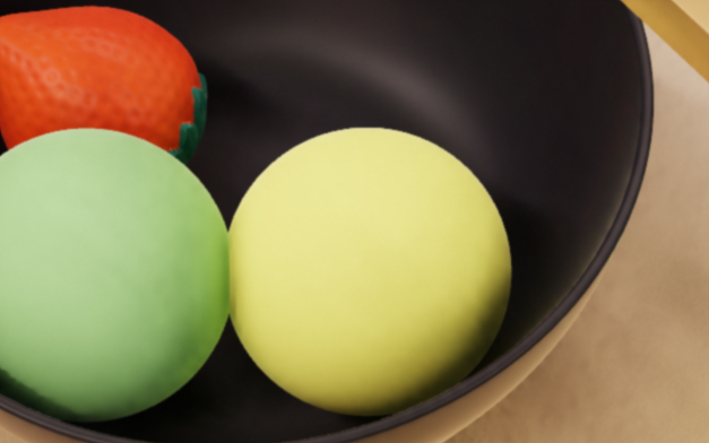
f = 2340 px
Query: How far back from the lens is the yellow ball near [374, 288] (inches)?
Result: 18.1
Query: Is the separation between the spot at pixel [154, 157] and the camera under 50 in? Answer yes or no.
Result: yes
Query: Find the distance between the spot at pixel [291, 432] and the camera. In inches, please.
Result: 19.7
